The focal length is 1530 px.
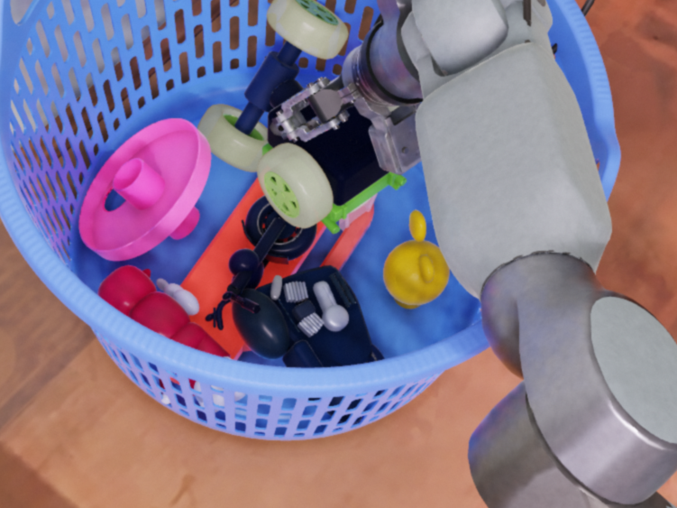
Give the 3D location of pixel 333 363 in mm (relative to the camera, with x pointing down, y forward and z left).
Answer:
(92, 1285, 4)

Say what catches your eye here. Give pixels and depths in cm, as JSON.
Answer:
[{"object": "yellow toy", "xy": [411, 288], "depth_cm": 130.8}, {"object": "black toy motorcycle", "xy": [302, 319], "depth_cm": 128.5}]

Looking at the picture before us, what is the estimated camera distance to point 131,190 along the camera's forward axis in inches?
51.69

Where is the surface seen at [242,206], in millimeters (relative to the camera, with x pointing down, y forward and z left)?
(-43, 1369, 86)

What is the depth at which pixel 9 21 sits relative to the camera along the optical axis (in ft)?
3.768

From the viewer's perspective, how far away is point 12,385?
1.301 meters

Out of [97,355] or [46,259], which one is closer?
[46,259]

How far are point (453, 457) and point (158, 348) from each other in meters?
0.365

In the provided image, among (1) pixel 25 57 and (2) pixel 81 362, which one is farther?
(2) pixel 81 362

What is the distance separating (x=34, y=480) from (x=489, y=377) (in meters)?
0.402

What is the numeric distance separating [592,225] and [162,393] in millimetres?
487

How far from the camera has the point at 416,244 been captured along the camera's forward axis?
131.8 cm

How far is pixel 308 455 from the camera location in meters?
1.297

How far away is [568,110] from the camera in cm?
97.1

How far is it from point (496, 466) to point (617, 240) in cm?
64.7

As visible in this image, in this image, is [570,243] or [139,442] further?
[139,442]

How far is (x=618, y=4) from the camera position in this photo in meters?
1.555

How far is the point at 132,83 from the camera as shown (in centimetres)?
137.3
